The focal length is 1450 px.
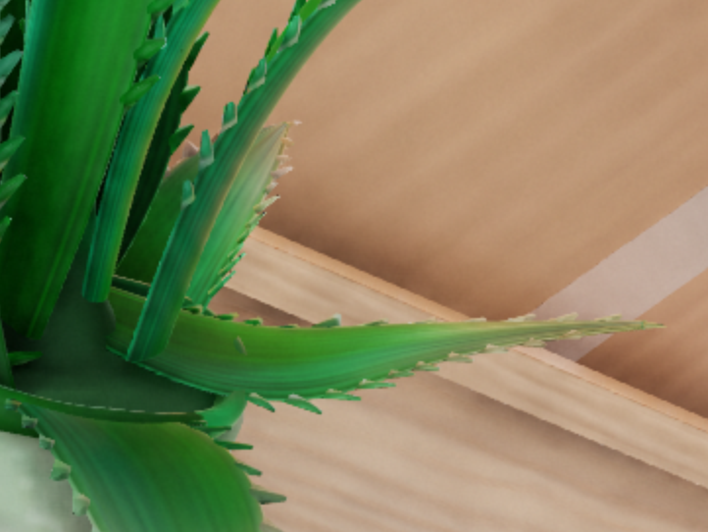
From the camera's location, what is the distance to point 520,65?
9.07 inches

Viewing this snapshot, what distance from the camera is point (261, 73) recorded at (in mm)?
78

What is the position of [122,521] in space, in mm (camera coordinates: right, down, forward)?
(-12, 13, 71)

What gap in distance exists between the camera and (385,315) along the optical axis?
20.6 cm

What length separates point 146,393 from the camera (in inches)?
3.53

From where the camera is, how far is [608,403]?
0.217 meters

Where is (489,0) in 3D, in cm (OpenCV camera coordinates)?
(2.0, -4.0, 22.7)

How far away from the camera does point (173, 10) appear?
8.4cm

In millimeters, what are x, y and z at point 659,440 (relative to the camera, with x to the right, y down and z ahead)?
(44, 26, 221)

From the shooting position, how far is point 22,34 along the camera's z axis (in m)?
0.090

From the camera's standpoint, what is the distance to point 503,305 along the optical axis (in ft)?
0.782

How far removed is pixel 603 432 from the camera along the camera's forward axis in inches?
8.59
